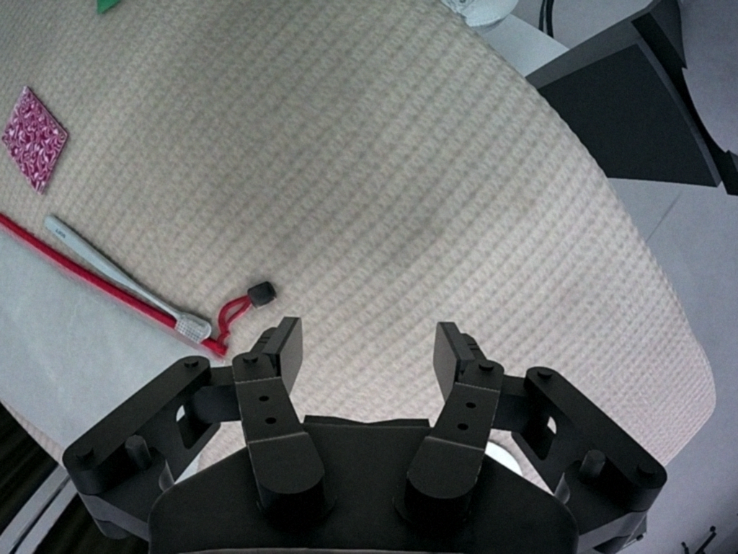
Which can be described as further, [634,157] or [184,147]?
[634,157]

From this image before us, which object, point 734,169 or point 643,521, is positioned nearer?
point 734,169

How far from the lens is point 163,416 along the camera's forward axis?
0.08 metres

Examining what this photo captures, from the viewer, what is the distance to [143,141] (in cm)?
20.6

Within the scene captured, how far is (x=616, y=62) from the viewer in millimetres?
219

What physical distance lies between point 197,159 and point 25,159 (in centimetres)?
17.8

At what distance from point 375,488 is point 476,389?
3.8cm

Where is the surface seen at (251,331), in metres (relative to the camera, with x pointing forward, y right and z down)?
(0.240, -0.079, 0.037)

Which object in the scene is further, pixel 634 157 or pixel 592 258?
pixel 634 157

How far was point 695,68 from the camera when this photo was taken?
0.16m

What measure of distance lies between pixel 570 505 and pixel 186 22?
302mm

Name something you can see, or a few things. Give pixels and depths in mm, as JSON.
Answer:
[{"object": "pink patterned card", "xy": [39, 156], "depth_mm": 201}, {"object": "grey toothbrush", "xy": [202, 332], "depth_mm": 223}]

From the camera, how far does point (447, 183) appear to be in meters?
0.21

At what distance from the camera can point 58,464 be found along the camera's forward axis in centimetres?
42.7

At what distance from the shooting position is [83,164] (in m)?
0.21

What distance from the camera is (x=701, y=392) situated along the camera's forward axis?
258 mm

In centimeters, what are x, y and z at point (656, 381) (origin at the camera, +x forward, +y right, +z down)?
(25.3, 25.9, 9.4)

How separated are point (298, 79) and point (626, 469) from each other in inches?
9.23
